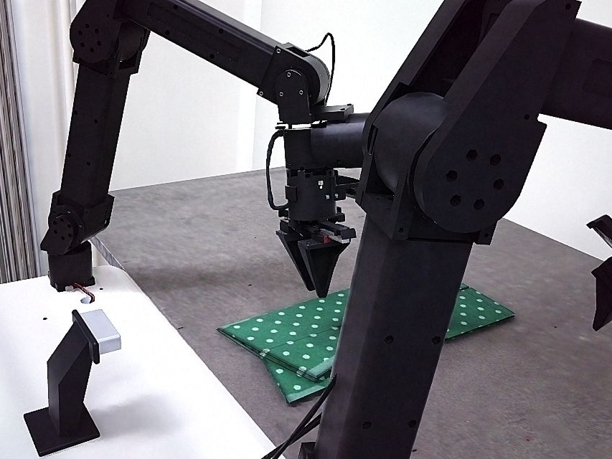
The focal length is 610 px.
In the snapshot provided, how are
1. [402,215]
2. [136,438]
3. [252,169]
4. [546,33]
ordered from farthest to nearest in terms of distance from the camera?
[252,169]
[136,438]
[402,215]
[546,33]

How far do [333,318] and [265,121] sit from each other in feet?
4.122

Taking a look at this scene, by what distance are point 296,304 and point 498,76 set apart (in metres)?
0.644

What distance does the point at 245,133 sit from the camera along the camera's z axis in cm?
205.7

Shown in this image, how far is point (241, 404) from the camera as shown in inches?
27.38

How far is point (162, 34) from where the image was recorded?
2.305 feet

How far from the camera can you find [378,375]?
0.358m

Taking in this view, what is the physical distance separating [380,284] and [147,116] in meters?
1.624

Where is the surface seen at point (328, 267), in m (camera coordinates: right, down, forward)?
(0.027, 0.046, 0.734)

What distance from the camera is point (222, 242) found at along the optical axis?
1.083 m

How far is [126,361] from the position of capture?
2.432 feet

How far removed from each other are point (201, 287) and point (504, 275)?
1.667 ft

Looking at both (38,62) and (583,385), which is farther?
(38,62)

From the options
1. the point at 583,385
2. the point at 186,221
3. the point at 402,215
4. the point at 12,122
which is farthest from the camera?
the point at 12,122

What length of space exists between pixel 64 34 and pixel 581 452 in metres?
1.563

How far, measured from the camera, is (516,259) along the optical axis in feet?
3.648

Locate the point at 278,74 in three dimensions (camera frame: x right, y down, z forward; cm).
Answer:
(-3.0, -17.1, 68.1)

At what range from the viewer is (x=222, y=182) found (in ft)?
4.497

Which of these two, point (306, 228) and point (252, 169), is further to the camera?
point (252, 169)

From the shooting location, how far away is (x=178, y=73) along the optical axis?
6.047 ft

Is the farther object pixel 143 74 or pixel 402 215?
pixel 143 74

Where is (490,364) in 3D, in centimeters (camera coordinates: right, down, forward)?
(23.9, 17.6, 80.6)

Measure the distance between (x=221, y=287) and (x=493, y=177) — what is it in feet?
2.230
